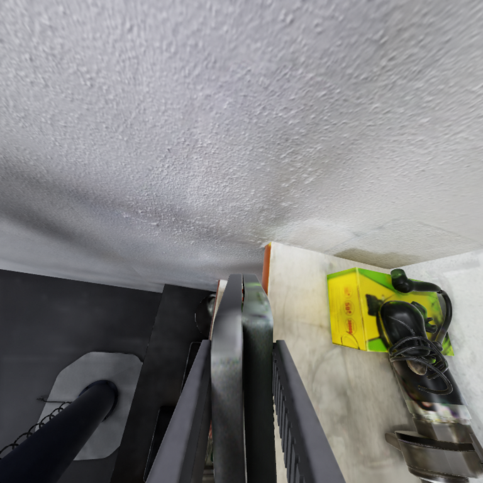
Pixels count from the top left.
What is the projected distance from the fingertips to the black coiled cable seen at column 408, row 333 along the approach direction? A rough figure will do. 12 centimeters
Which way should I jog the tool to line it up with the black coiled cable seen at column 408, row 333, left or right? Right
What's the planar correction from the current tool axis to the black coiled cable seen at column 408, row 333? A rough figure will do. 20 centimeters to the right and 7 centimeters down
